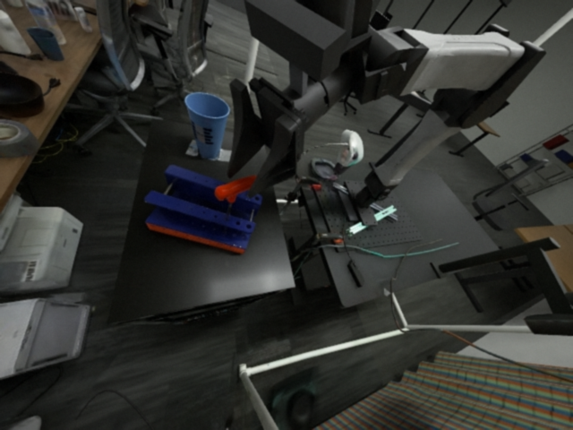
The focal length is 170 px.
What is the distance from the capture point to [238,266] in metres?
0.371

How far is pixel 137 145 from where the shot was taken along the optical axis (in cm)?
151.1

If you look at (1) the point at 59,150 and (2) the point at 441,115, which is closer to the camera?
(2) the point at 441,115

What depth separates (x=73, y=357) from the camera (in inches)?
31.39

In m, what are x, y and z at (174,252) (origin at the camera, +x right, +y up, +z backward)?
(-0.220, -0.073, -0.342)

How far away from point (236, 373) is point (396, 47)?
1430 millimetres

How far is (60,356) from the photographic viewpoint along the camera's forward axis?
28.69 inches

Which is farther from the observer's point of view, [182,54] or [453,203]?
[182,54]

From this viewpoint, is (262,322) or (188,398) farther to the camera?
(262,322)

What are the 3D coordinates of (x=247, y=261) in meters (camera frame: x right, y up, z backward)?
(-0.085, -0.101, -0.383)

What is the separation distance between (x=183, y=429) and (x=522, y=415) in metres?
1.509

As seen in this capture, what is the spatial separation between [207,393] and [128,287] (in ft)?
3.459

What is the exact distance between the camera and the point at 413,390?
103.3 cm

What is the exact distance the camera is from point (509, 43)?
0.249m

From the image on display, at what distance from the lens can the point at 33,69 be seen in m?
0.713

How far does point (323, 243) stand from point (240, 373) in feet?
3.200

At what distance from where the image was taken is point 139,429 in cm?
79.8
